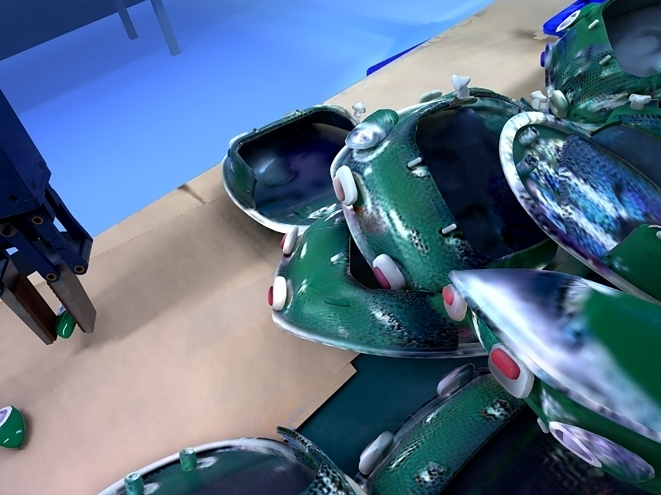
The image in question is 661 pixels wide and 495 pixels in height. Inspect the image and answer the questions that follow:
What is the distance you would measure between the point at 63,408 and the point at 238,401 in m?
0.128

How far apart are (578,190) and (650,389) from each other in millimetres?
165

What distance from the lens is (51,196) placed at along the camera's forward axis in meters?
0.348

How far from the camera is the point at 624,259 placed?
0.976ft

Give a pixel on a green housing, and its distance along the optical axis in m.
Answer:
(581, 361), 0.207 m

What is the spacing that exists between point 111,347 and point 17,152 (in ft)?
0.551

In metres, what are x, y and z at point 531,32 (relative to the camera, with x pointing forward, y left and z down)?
(0.694, -0.250, -0.268)

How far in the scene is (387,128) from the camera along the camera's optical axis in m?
0.344

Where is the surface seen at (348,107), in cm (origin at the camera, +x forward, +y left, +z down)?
(63.7, -2.1, -16.0)

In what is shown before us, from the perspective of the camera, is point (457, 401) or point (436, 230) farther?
point (436, 230)

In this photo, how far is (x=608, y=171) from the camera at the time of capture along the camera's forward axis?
37.7 centimetres

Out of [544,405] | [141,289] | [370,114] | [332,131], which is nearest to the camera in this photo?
[544,405]

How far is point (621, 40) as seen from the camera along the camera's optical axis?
18.29 inches

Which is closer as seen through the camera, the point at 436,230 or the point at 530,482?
the point at 530,482

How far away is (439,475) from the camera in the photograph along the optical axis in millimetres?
247

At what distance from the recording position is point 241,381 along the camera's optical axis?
1.230ft

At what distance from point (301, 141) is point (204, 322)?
0.215 meters

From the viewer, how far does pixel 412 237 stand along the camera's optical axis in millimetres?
328
